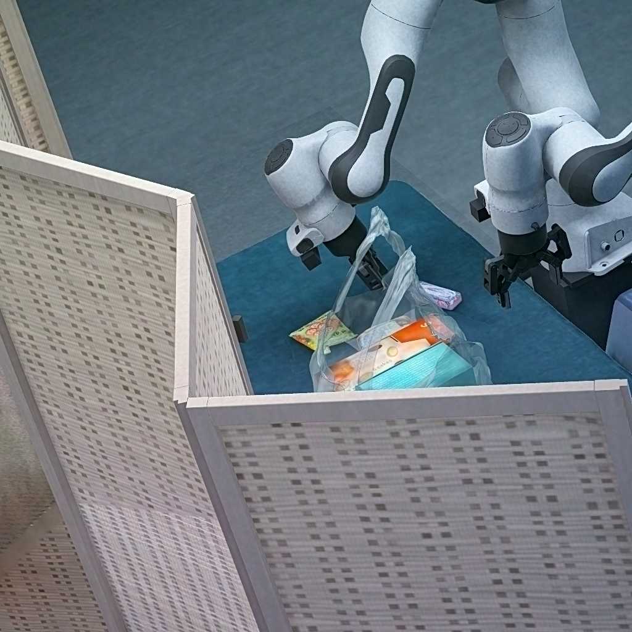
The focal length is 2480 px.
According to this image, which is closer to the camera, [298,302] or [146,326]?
[146,326]

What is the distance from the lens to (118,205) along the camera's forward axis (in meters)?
3.250

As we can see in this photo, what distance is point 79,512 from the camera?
151.14 inches

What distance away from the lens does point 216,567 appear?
12.056ft

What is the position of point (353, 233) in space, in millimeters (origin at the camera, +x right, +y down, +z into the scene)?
(64, -141, 4264)

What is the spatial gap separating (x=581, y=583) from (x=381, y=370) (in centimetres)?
138.0

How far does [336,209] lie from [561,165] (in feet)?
2.106

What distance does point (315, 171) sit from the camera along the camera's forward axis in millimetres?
4194

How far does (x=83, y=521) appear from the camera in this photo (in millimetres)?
3851

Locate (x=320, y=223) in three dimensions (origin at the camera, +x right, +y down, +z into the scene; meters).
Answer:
(0.007, -0.157, 4.230)

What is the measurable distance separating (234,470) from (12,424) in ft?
5.691

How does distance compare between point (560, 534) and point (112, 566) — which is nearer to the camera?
point (560, 534)

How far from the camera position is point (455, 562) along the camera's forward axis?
2.849 metres

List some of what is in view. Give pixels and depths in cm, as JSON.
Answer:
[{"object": "clear plastic bag", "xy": [342, 336], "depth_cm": 420.9}]

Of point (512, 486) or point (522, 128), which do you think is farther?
point (522, 128)

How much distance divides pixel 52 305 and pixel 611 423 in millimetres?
1106

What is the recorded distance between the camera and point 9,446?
179.21 inches

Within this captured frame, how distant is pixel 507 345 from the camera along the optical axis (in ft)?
14.288
